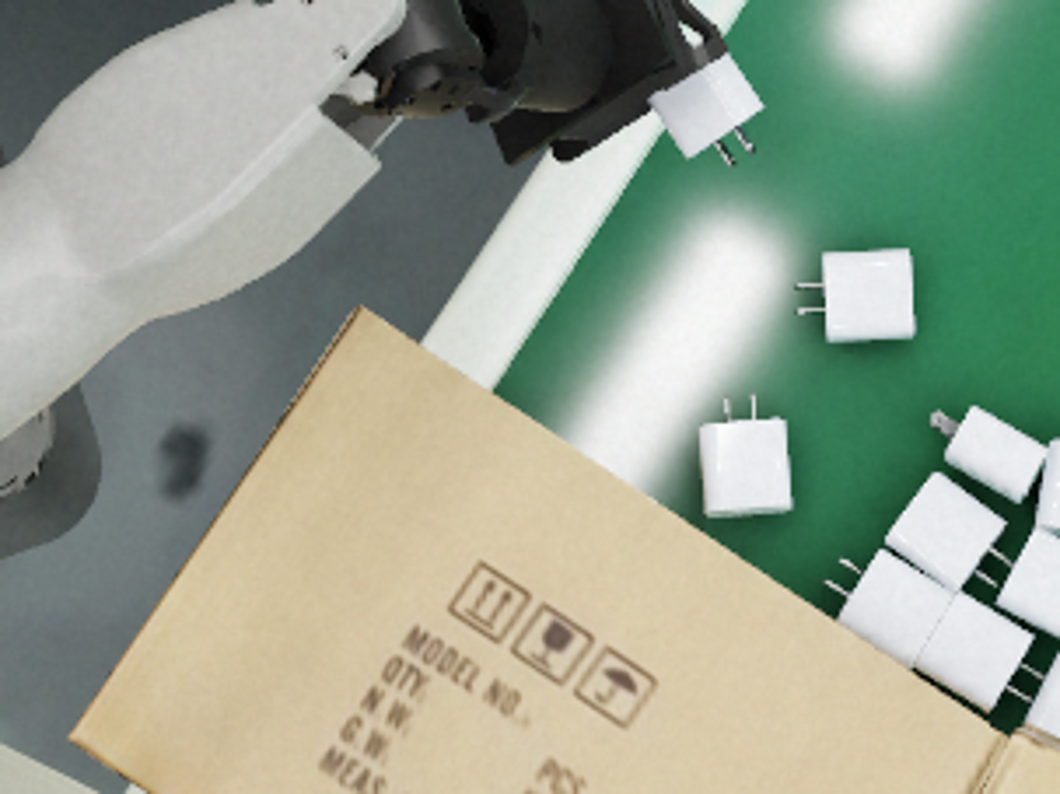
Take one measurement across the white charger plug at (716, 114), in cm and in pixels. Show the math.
Actual span ≈ 4.4 cm
Edge pixels: (675, 142), (752, 91)
Apparent span = √((752 − 675)² + (142 − 91)²) = 92 px
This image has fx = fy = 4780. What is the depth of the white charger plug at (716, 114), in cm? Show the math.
Distance from the camera = focal length × actual span ÷ apparent span = 4780 × 4.4 ÷ 92 = 228.6 cm
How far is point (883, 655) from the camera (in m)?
2.259
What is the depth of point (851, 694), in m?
2.255
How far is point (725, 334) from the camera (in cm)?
235.3
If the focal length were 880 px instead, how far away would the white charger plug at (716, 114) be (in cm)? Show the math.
Distance from the camera = focal length × actual span ÷ apparent span = 880 × 4.4 ÷ 92 = 42.1 cm
